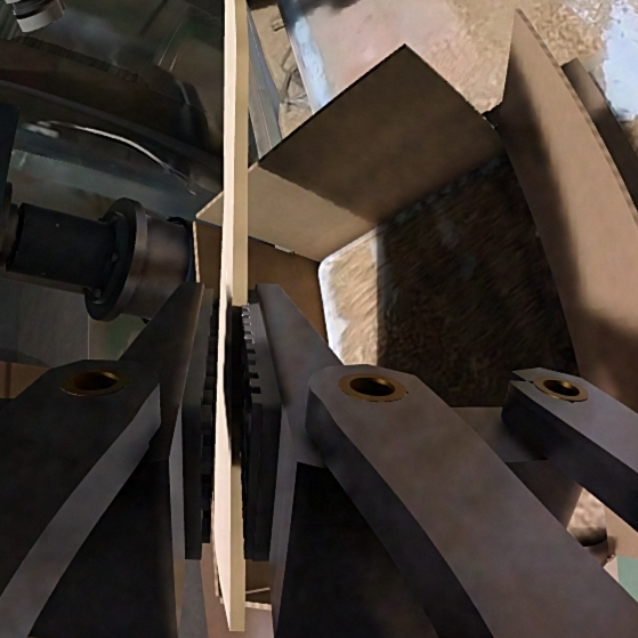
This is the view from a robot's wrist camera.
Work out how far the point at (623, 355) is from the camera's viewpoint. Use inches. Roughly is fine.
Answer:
7
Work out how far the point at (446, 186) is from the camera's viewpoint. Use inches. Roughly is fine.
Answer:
14
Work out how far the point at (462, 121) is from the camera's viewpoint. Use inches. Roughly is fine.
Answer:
11
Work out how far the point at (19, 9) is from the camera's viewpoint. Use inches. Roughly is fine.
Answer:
15
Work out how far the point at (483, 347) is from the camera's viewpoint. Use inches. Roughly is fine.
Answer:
12
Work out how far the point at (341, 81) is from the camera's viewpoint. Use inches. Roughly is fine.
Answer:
24
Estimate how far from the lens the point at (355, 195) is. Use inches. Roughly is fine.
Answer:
14
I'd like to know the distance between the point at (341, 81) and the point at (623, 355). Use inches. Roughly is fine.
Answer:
20
